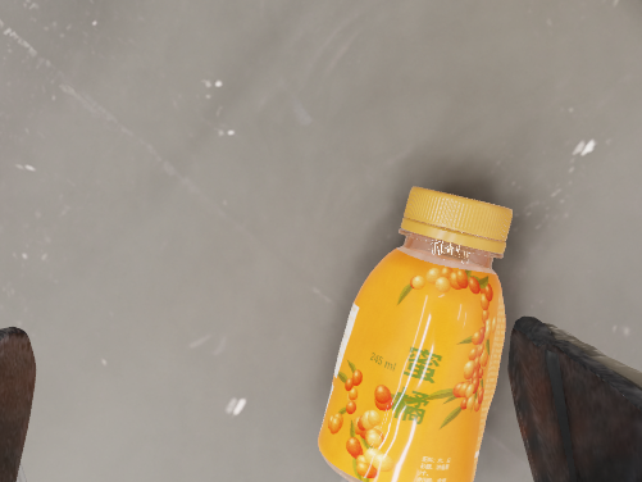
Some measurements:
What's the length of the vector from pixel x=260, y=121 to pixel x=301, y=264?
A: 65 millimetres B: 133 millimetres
A
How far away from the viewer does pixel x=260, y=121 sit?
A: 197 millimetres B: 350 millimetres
B
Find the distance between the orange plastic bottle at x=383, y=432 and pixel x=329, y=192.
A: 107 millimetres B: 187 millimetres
A
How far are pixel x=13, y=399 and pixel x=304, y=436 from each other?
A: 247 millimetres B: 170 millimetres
A
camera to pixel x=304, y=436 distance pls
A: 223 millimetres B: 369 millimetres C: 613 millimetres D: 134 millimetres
B
